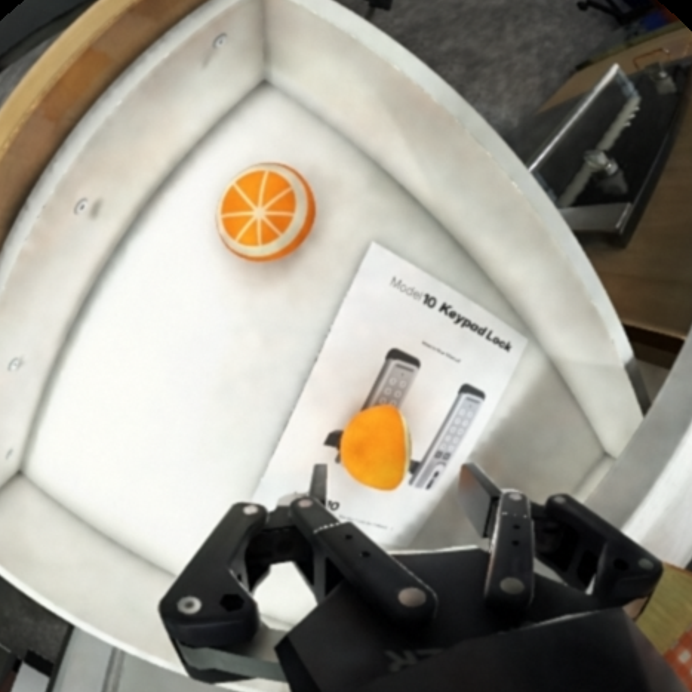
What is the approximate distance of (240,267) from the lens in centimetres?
20.9

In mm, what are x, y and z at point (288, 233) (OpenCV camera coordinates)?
(-29, -58, 170)

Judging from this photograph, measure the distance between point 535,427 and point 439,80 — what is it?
0.924ft

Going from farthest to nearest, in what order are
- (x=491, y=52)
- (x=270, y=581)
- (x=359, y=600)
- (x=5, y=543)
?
(x=491, y=52) → (x=270, y=581) → (x=5, y=543) → (x=359, y=600)

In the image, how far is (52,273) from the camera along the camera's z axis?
0.134 m

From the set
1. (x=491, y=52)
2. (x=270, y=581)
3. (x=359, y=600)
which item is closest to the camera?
(x=359, y=600)

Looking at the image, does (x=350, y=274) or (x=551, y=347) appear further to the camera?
(x=551, y=347)

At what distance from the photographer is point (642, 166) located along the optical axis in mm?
241

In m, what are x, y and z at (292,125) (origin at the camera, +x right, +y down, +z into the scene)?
(-0.034, -0.148, 0.197)

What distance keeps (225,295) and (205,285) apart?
15 millimetres

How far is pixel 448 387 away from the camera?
9.81 inches

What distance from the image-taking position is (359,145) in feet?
0.675

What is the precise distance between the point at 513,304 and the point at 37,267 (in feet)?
1.002

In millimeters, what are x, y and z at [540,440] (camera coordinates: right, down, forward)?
(185, 85, 283)

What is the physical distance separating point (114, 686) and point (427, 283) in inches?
18.07

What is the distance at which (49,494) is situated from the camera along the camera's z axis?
0.202 metres

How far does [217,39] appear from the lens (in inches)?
4.40

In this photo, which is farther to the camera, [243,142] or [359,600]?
[243,142]

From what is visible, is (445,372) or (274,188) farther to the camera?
(445,372)

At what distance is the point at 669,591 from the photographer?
80mm

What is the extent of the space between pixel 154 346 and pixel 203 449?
0.266 feet

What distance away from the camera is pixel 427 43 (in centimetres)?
83.5

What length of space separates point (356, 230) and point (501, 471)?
0.791 feet
